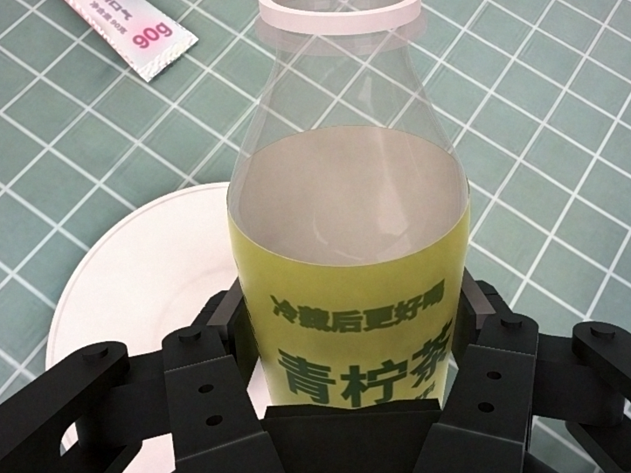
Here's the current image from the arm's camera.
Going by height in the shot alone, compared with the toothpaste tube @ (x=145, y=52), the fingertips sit lower.
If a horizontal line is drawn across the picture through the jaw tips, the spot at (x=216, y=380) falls below it.
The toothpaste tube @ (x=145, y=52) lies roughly 303 mm from the fingertips.
